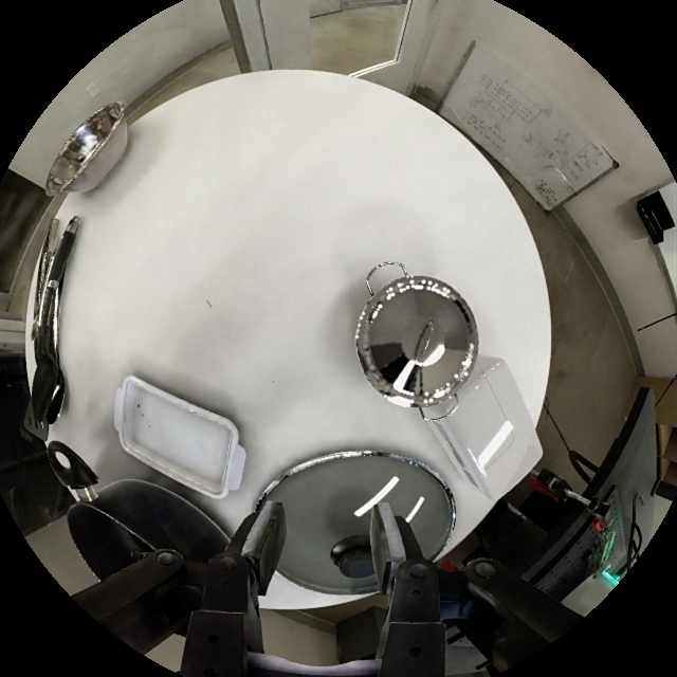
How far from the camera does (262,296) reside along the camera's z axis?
249 mm

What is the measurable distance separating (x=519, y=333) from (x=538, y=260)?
0.371ft

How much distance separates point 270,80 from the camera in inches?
10.26

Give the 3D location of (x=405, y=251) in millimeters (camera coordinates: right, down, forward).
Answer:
(71, -93, 256)

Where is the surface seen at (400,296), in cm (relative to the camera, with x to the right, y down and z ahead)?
(4.6, -3.1, 18.5)

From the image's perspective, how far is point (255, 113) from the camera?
0.843 ft

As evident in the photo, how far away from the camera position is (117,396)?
218 mm

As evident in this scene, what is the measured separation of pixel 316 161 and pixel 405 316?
0.223 m

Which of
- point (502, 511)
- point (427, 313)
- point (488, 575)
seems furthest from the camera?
point (502, 511)

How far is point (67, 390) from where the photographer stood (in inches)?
9.17

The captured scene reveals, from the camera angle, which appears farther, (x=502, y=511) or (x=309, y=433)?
(x=502, y=511)

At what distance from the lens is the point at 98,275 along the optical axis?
0.793ft

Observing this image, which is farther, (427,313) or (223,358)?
(223,358)

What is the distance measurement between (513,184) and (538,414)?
4.721 ft

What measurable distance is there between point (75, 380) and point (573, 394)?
6.294 ft

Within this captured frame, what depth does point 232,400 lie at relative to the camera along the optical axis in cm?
24.4

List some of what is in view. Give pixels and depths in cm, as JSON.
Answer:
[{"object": "black kitchen utensil", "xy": [49, 361], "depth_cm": 22.2}, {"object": "whiteboard", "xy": [530, 128], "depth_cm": 71.5}, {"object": "steel bowl", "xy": [113, 159], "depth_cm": 22.0}, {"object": "white rectangular dish", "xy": [144, 407], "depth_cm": 23.7}]

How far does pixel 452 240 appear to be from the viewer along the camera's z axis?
0.259m
